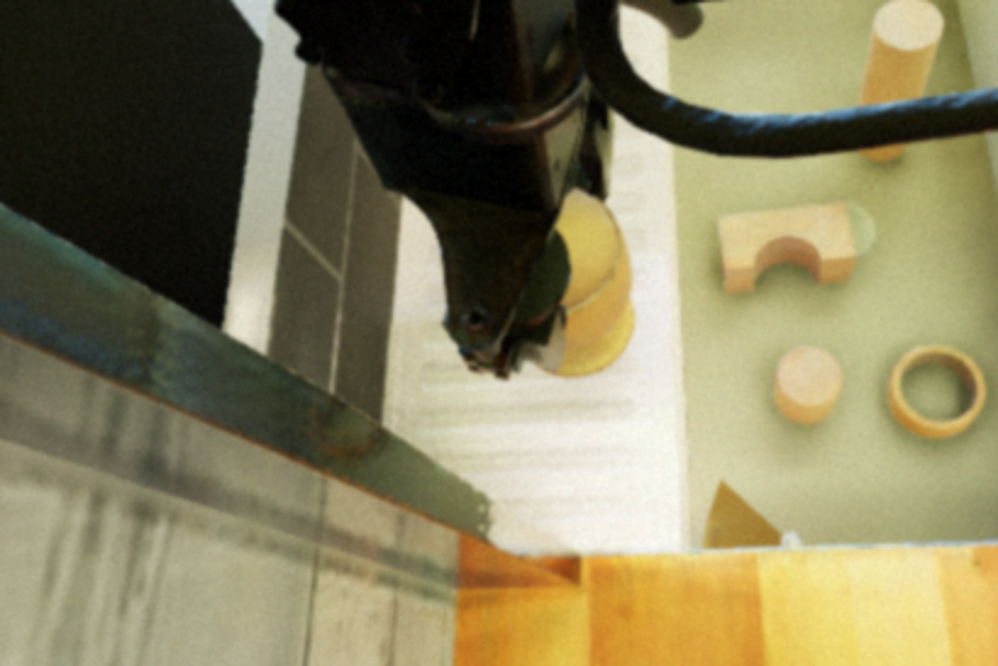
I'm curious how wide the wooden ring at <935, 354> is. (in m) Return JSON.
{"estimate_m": 0.040}
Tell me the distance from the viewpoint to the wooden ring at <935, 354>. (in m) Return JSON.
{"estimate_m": 0.416}
